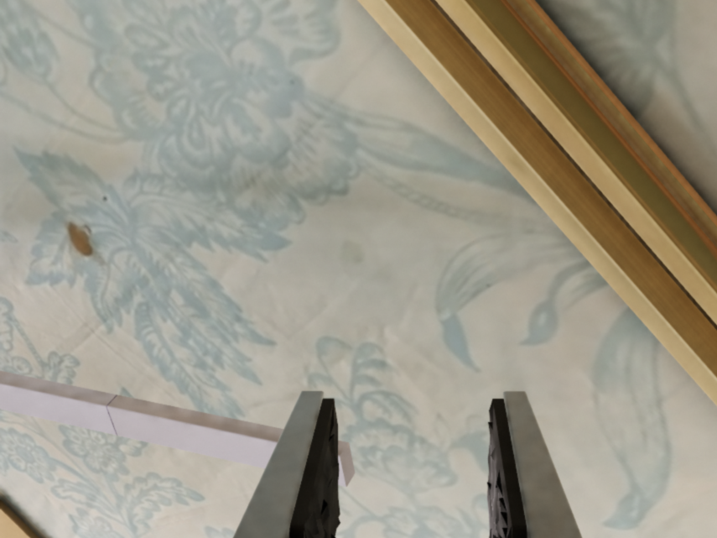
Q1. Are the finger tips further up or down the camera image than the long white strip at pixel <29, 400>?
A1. down

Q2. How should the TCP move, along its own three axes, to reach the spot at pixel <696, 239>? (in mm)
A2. 66 to the right, 23 up, 66 forward

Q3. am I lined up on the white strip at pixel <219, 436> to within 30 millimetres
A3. no

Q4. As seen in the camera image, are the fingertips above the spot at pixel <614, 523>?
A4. yes

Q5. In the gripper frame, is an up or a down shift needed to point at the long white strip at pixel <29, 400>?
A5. down

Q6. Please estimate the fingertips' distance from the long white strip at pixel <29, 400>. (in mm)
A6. 138

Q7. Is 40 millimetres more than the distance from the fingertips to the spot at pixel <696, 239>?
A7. no

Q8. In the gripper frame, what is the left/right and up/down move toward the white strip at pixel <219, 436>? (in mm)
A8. 49 to the left, 25 down

